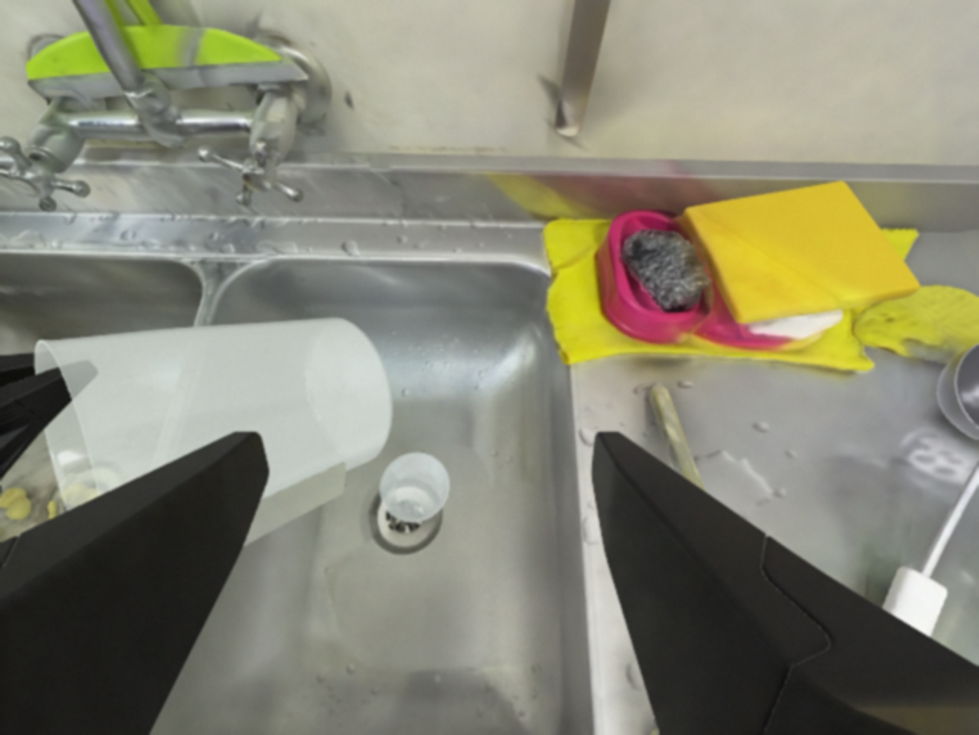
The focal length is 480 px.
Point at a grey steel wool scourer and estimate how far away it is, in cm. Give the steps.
Location: (658, 258)
Edges: (642, 229), (692, 306)
Apparent size = √((692 − 642)² + (306 − 229)²) = 92 px
Physical size ≈ 8.1 cm
Distance from the camera = focal length × physical size ÷ apparent size = 480 × 8.1 ÷ 92 = 42.3 cm
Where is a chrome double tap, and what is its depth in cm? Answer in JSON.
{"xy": [132, 123], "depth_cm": 34.2}
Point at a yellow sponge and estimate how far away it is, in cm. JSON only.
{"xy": [751, 258], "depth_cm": 39.1}
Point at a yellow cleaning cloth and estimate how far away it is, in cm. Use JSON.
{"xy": [580, 293], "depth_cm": 43.2}
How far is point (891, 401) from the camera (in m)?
0.389
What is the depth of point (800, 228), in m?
0.389
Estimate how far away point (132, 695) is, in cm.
6.1
